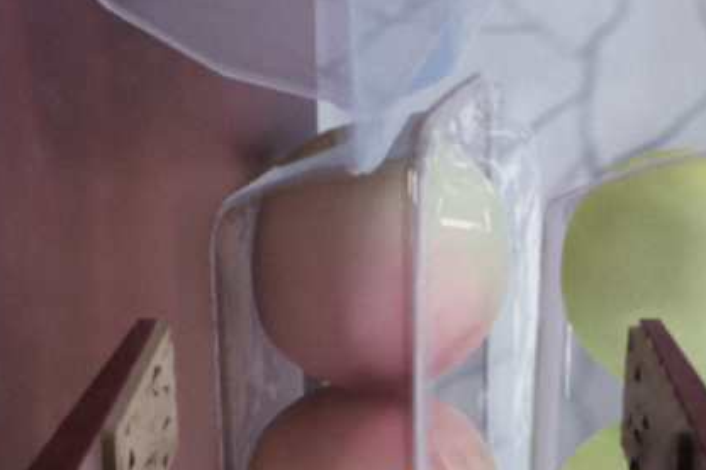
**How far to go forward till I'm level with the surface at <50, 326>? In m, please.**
0.034

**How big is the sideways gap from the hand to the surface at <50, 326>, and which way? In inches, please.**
2.7 left

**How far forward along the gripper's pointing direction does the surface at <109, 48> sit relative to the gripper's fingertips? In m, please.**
0.069

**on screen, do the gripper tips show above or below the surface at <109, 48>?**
Below.

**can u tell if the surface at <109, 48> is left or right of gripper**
left

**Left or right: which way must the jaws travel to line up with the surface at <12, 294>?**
left

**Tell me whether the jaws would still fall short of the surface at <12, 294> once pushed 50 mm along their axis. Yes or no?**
No.

